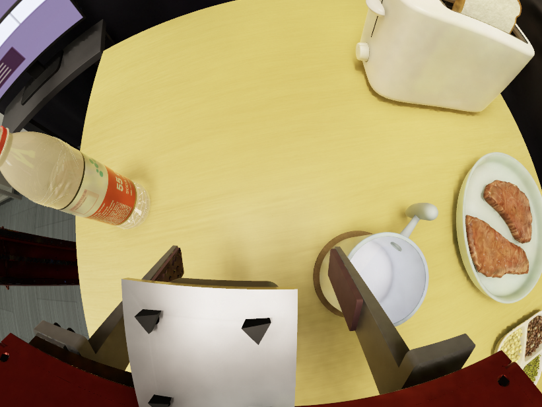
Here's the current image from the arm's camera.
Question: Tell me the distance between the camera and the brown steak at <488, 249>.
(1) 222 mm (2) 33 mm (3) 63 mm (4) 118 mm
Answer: (1) 222 mm

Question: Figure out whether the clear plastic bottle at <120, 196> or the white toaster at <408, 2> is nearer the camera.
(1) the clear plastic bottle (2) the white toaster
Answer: (2) the white toaster

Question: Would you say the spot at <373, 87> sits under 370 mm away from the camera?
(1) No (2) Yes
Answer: (2) Yes

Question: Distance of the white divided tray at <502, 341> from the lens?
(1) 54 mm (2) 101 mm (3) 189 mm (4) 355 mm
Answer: (3) 189 mm

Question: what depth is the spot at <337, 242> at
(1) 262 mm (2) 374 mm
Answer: (1) 262 mm

